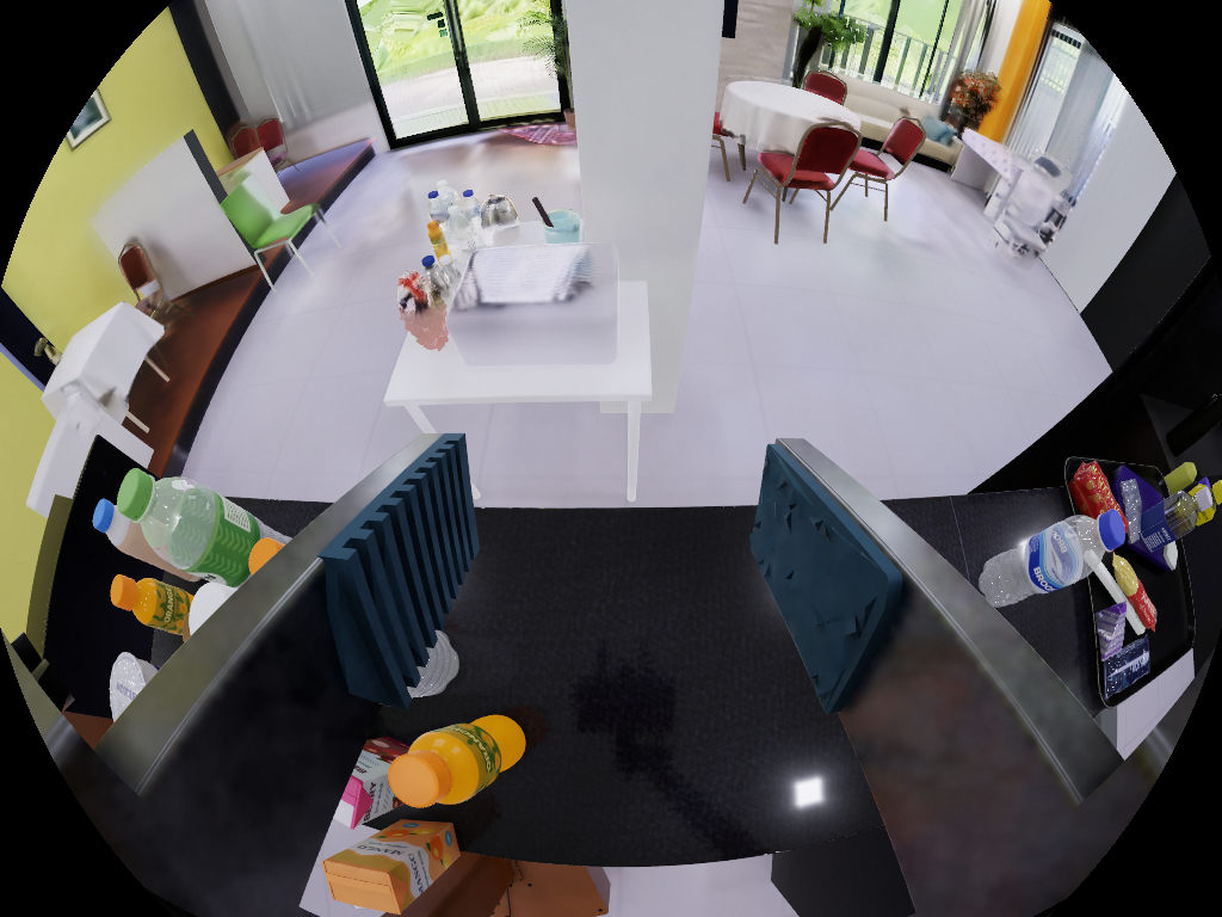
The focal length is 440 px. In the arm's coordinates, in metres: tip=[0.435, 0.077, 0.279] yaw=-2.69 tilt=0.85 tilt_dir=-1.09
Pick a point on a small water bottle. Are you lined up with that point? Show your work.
Small water bottle: pixel (1072, 559)
Spot straight below the gripper: (621, 632)
Error right in the picture ~ 0.369 m
Error up in the picture ~ -0.004 m
Picture right, in the arm's axes = (cos(yaw), sin(yaw)) = (cos(-2.69), sin(-2.69)) = (-0.900, -0.436)
Picture up, in the arm's axes = (-sin(yaw), cos(yaw)) = (0.436, -0.900)
Move = error right * picture right + error up * picture up = 0.369 * (-0.900, -0.436) + (-0.004) * (0.436, -0.900) = (-0.334, -0.157) m
Target = tip + move = (0.435, 0.077) + (-0.334, -0.157) = (0.101, -0.080) m
Distance to move = sqrt((-0.334)**2 + (-0.157)**2) = 0.369 m
Lined up (within 0.02 m)? 0.369 >= 0.02, so no
